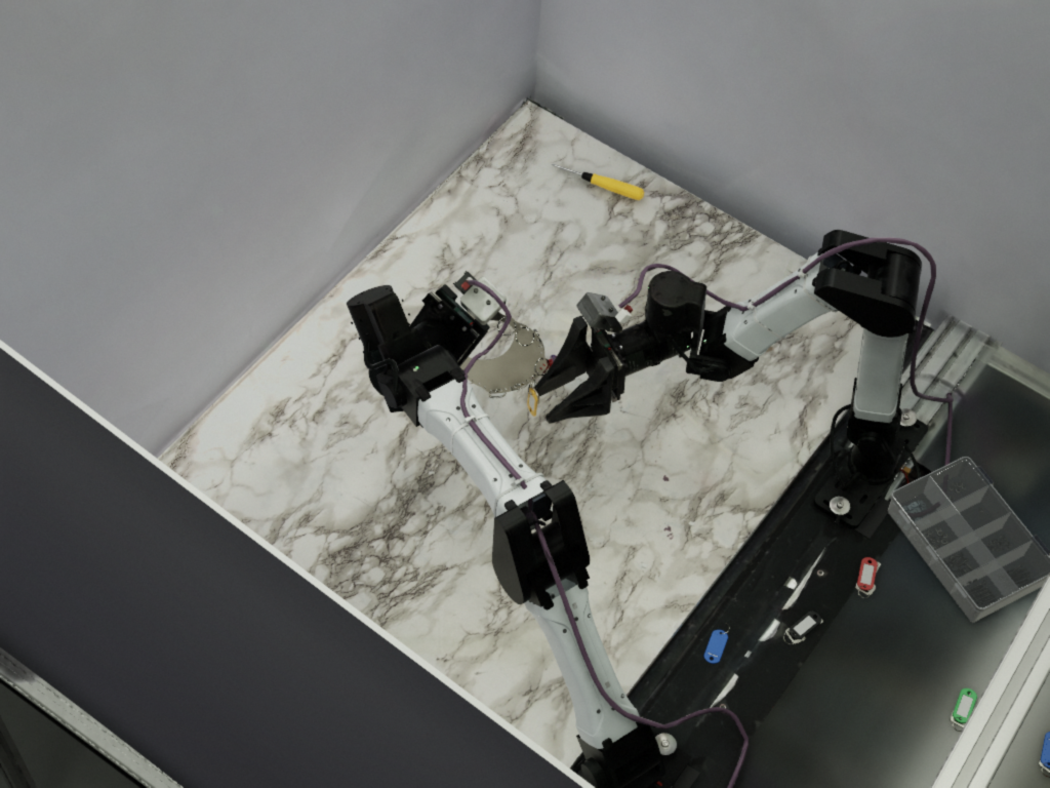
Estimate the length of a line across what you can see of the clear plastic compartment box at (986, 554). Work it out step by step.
True size ≈ 20.3 cm
Endpoints: (926, 475), (1019, 598)
Apparent size = √((1019 - 926)² + (598 - 475)²) = 154 px
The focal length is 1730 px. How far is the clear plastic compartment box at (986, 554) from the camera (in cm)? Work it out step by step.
Depth = focal length × true size / apparent size = 1730 × 20.3 / 154 = 228.0 cm
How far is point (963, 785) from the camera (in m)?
1.09
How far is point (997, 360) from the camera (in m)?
2.51
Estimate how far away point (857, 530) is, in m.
2.33
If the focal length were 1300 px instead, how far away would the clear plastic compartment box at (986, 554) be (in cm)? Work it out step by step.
Depth = focal length × true size / apparent size = 1300 × 20.3 / 154 = 171.4 cm
